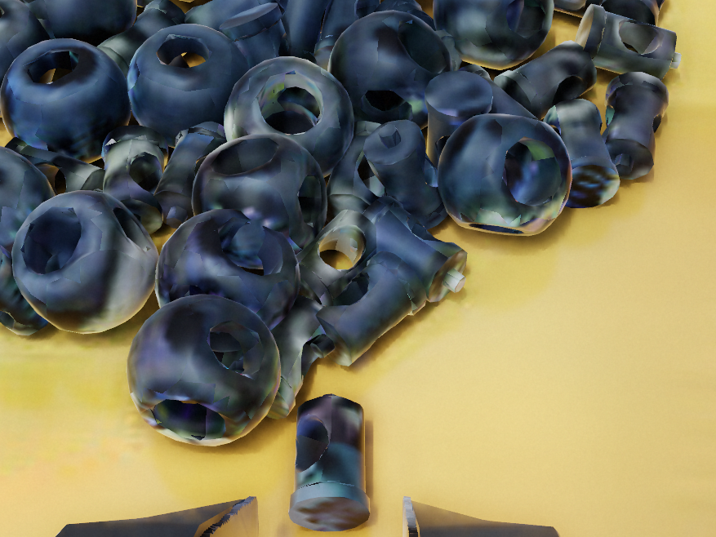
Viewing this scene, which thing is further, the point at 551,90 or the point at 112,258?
the point at 551,90

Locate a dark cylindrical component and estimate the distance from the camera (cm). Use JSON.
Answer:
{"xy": [337, 437], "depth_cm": 13.7}

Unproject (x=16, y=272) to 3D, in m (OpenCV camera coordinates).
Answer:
(-0.042, 0.001, 0.146)

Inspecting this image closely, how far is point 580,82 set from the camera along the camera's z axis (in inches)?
6.95

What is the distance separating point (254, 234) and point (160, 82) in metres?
0.029

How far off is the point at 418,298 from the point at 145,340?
36 millimetres

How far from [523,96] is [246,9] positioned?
4.4cm

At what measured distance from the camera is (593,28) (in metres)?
0.174

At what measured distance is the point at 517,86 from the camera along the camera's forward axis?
0.560 ft

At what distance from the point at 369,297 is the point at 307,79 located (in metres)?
0.033

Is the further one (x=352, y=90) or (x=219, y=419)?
(x=352, y=90)

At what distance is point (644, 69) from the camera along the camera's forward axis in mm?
176

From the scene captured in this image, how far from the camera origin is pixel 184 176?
0.528 feet

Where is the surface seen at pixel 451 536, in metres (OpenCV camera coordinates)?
(0.007, 0.021, 0.090)

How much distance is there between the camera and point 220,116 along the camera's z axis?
16.7 cm

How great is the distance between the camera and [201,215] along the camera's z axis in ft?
0.483

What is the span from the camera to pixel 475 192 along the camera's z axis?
6.02 inches
